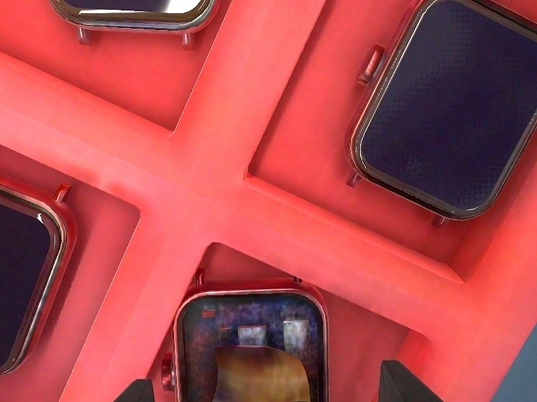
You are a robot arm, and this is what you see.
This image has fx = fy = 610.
the smartwatch near (431, 80) approach depth from fingertips (m) = 0.04
forward end effector travel left to point (505, 40) (m) = 0.04
range to point (4, 90) (m) = 0.12
